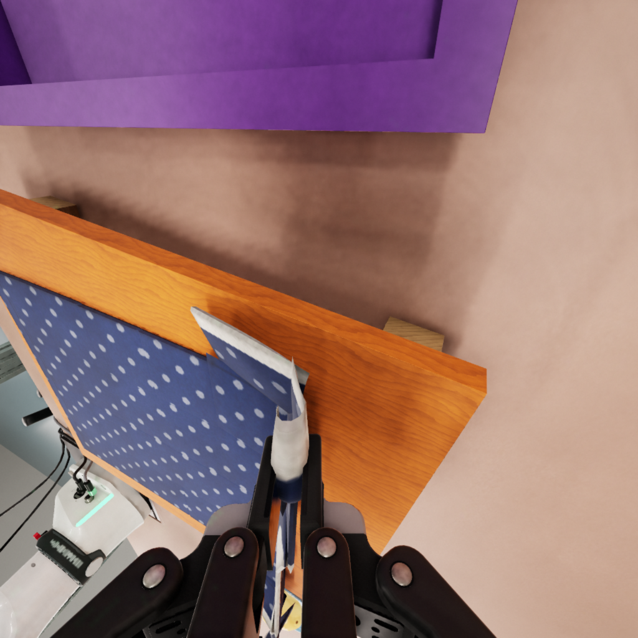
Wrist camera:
How far is it from the surface at (583,215) over to the polka dot cloth at (136,406)?
A) 20.5 centimeters
B) 38.0 centimeters
Answer: B
How far is it from the surface at (461,376) over to the surface at (617,614)?
A) 16.4 centimeters
B) 32.9 centimeters
C) 8.2 centimeters
Answer: B
How far is it from the surface at (400,548) over to the surface at (25,352)?
A) 78.6 centimeters
B) 35.9 centimeters
Answer: A
How far is it from the surface at (353,457) over to the surface at (493,357)?
A) 6.3 centimeters
B) 11.7 centimeters
Answer: B
How do the surface at (461,376) and the polka dot cloth at (136,406) compare, which is closer to the camera?
A) the surface at (461,376)
B) the polka dot cloth at (136,406)
Answer: A
How far is the surface at (583,215) from where the picture was taken?
A) 73.4 centimeters
B) 159.1 centimeters
C) 33.8 centimeters
D) 15.6 centimeters
Answer: D
